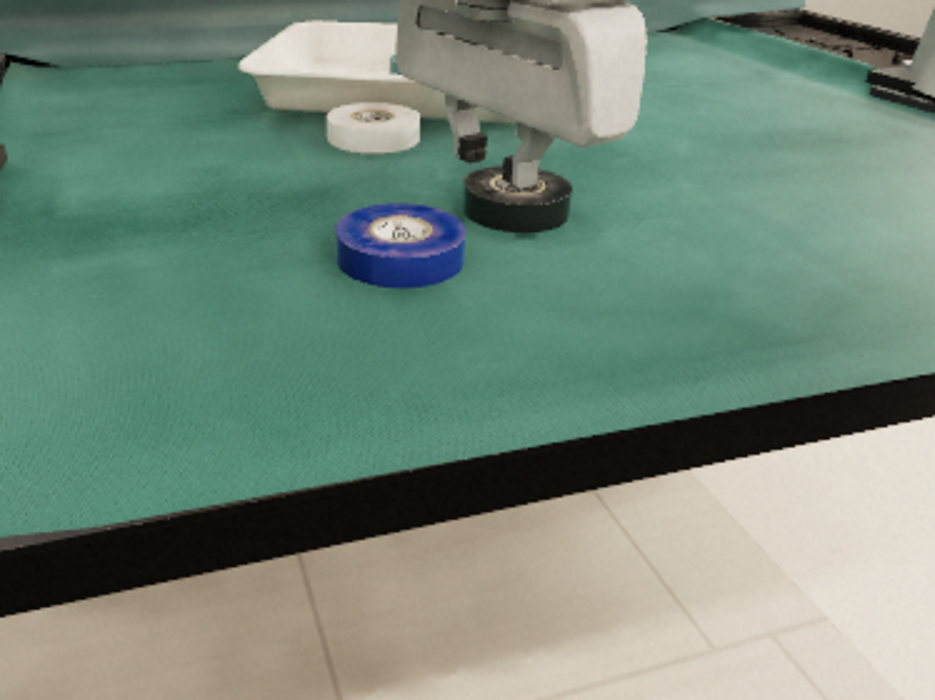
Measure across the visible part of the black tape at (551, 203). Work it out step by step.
True size ≈ 6.9 cm
Edges: (462, 198), (571, 198)
Size in pixels = 571 - 462 = 109 px
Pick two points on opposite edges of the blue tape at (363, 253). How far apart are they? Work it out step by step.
True size ≈ 7.3 cm
Edges: (335, 245), (465, 245)
Size in pixels = 465 - 335 = 130 px
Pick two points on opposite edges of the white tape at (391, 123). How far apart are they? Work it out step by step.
True size ≈ 7.4 cm
Edges: (327, 127), (420, 127)
Size in pixels = 420 - 327 = 93 px
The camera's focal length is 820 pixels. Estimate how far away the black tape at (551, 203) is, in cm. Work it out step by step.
Depth = focal length * true size / size in pixels = 820 * 6.9 / 109 = 51.9 cm
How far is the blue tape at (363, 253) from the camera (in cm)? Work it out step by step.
Depth = focal length * true size / size in pixels = 820 * 7.3 / 130 = 46.0 cm
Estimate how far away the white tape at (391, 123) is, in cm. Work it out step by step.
Depth = focal length * true size / size in pixels = 820 * 7.4 / 93 = 65.2 cm
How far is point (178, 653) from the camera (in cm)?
108.2
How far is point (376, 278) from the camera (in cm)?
45.0
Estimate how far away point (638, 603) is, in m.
1.16
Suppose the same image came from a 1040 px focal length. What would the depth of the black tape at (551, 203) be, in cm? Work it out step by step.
Depth = focal length * true size / size in pixels = 1040 * 6.9 / 109 = 65.8 cm
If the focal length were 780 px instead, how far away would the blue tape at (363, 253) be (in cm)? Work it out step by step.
Depth = focal length * true size / size in pixels = 780 * 7.3 / 130 = 43.8 cm
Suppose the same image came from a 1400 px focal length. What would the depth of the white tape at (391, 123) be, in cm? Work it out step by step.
Depth = focal length * true size / size in pixels = 1400 * 7.4 / 93 = 111.4 cm
